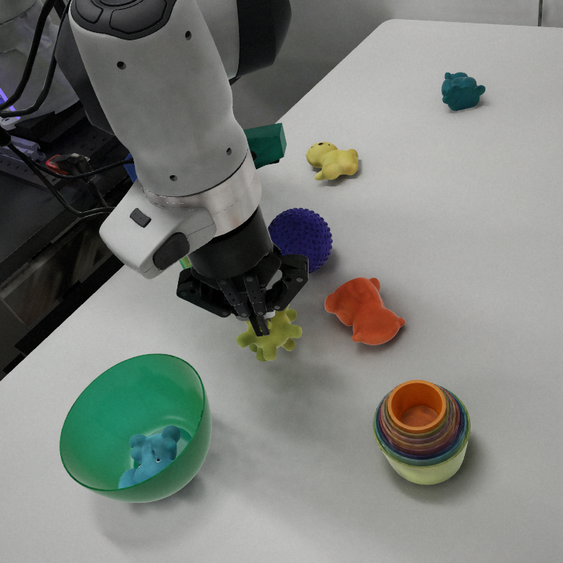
<question>Work out how far pixel column 168, row 196 is from the orange cup at pixel column 427, row 413.
1) 30.0 cm 2) 47.8 cm 3) 76.2 cm</question>
<answer>1</answer>
<question>Measure the straight-line distance from the teal animal toy at pixel column 457, row 83 to the green bowl at pixel column 152, row 389.
1) 29.9 cm 2) 64.4 cm</question>
<answer>2</answer>
<question>Which sits in front relative to the camera, the orange cup at pixel column 427, row 413 or the orange animal toy at pixel column 354, row 306?
1) the orange cup 2) the orange animal toy</question>
<answer>1</answer>
<question>Find which of the green bowl at pixel column 152, row 389 and the teal animal toy at pixel column 457, row 83 lies farther from the camera.
1) the teal animal toy 2) the green bowl</question>
<answer>1</answer>
